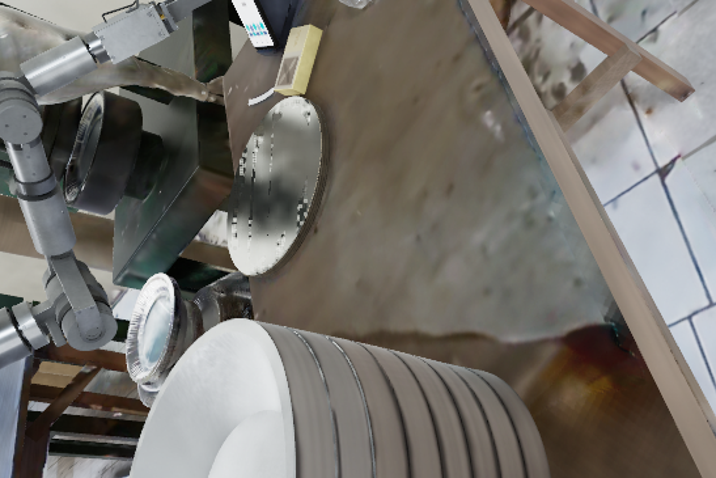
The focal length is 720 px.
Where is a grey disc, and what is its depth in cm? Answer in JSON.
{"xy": [280, 208], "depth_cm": 94.2}
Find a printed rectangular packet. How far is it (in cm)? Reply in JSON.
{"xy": [297, 62], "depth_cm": 97.6}
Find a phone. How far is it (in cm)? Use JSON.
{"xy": [266, 34], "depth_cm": 105.4}
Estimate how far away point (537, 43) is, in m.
1.815
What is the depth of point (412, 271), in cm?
71.7
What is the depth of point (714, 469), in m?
0.463
